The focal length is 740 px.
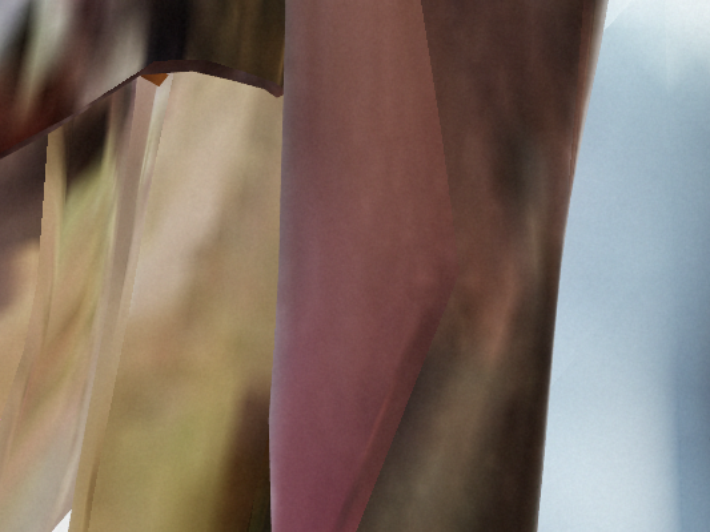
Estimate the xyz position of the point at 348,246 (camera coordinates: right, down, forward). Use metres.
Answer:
(-0.001, -0.002, 0.083)

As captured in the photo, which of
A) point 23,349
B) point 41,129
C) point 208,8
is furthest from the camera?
point 23,349

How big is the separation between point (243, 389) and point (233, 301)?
0.02 metres

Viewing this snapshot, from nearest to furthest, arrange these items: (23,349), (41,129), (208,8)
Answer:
(41,129) < (208,8) < (23,349)

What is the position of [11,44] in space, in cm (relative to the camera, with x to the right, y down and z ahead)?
(-2.9, -1.9, 6.3)

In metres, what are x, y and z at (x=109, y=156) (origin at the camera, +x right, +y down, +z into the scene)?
(-0.047, -0.021, 0.140)

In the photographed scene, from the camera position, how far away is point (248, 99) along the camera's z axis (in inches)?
5.52

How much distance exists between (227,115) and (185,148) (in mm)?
10

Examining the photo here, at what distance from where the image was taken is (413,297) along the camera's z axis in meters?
0.08

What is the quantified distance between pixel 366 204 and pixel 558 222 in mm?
21

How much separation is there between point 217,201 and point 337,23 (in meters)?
0.06

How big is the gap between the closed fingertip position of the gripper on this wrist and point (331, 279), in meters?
0.02

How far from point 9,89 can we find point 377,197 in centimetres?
3.7

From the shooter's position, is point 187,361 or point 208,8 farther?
point 187,361

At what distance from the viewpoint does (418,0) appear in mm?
73

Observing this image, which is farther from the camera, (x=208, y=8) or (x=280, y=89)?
(x=280, y=89)

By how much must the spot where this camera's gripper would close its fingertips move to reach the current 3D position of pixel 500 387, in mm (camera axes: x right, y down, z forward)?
(18, 6, 5)

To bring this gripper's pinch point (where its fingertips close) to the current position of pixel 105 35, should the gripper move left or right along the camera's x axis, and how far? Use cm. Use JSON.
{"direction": "left", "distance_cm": 2.2}

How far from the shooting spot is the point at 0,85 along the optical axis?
6.2 centimetres

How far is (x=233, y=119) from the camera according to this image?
0.458ft

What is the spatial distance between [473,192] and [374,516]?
3.5cm

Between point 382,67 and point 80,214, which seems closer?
point 382,67

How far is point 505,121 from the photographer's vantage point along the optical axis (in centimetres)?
7.3

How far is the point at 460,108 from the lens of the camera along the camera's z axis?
7.3 cm

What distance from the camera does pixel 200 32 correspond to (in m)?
0.10

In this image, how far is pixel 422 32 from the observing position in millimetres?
74

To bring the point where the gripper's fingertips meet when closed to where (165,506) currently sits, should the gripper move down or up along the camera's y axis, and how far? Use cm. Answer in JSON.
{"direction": "down", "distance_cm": 3.8}
